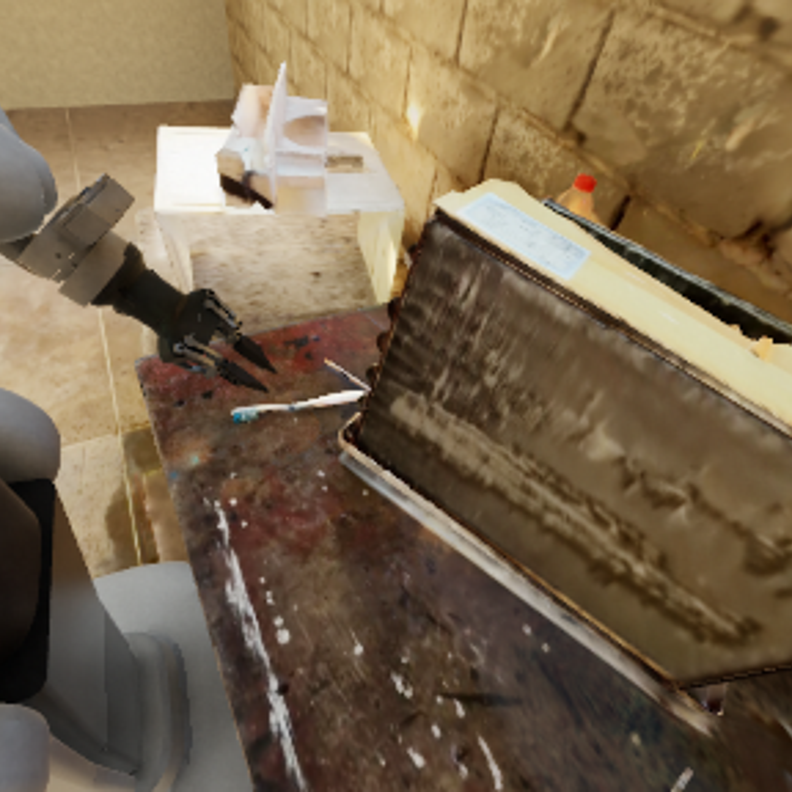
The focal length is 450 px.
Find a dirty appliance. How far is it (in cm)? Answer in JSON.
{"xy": [735, 518], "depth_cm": 29.7}
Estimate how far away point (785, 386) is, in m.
0.274
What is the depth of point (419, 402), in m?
0.416
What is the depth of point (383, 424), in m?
0.468
